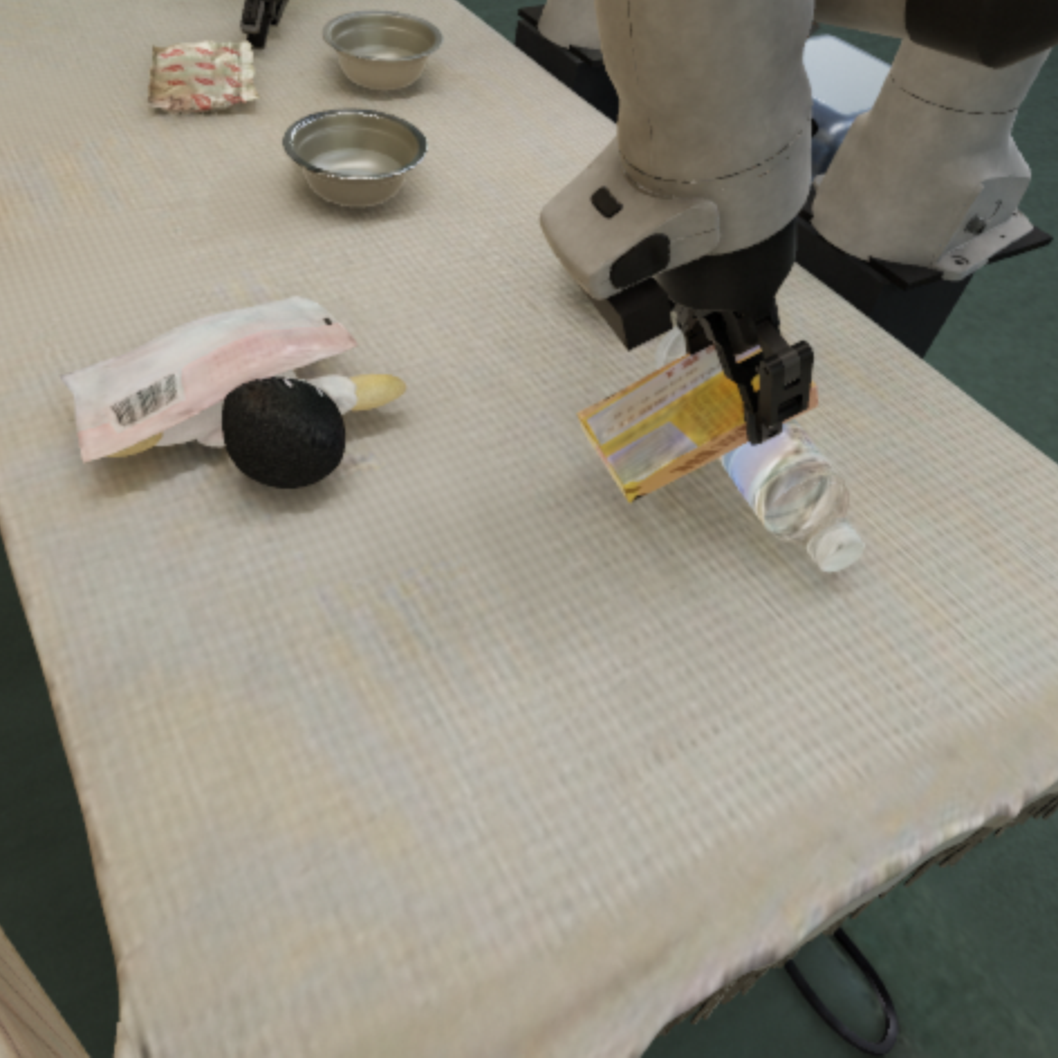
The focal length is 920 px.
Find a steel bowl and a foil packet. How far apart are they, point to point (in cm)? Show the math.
Steel bowl: pixel (359, 151), depth ≈ 92.4 cm
Foil packet: pixel (202, 79), depth ≈ 100.3 cm
Gap in the image plane ≈ 20.6 cm
Depth gap = 100.3 − 92.4 = 7.9 cm
Distance = √(gap in the image plane² + depth gap²) = √(20.6² + 7.9²) = 22.1 cm
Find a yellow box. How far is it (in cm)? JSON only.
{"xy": [673, 442], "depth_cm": 58.4}
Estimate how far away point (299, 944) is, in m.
0.443
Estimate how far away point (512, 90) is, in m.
1.068
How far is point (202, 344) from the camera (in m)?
0.655
